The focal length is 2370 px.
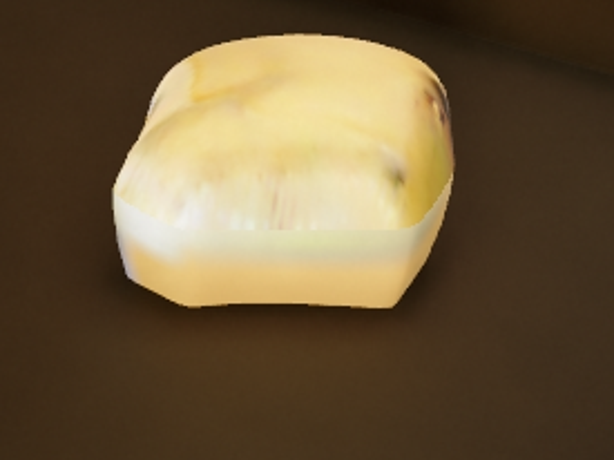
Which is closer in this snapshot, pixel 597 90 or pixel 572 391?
pixel 572 391

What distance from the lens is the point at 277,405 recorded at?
0.878ft

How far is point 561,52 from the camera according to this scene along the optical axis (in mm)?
354

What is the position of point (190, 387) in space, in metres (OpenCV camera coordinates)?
(-0.013, 0.018, 0.269)

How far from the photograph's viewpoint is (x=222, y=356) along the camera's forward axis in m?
0.276

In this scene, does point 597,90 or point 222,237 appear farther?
point 597,90

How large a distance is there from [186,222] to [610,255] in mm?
59

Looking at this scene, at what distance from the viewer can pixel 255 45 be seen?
0.294 meters

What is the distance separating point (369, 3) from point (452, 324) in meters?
0.094

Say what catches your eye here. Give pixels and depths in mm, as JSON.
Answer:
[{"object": "pale yellow chunk", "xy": [289, 132], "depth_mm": 280}]

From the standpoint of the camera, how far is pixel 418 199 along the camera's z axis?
28.2cm

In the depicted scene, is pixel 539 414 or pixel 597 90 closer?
pixel 539 414

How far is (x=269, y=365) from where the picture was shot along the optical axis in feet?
0.902

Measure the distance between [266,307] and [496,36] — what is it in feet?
0.290

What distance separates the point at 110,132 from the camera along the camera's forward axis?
0.324 meters

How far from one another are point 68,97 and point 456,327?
0.249 feet

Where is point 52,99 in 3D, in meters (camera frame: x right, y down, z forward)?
(-0.035, -0.018, 0.331)

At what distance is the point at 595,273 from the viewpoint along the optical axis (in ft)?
0.982
